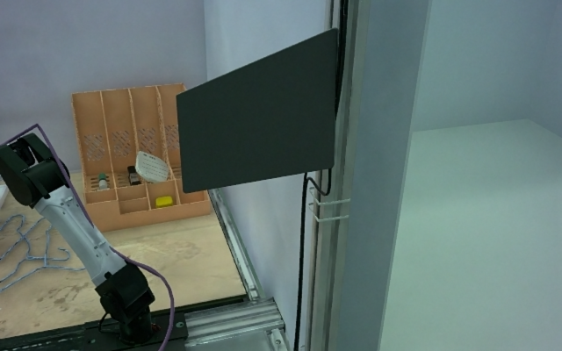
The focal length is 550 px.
Question: Estimate the camera's range to the point at column 197, row 196. Tell me briefly.
Answer: 5.2 ft.

Question: Estimate the camera's range to the point at column 183, row 62. Tell me briefly.
Answer: 5.6 ft.

Question: Estimate the camera's range to the point at column 125, row 32. Tell me briefly.
Answer: 5.3 ft.

Question: Estimate the camera's range to the point at column 136, row 2. Tell me briefly.
Answer: 5.2 ft.

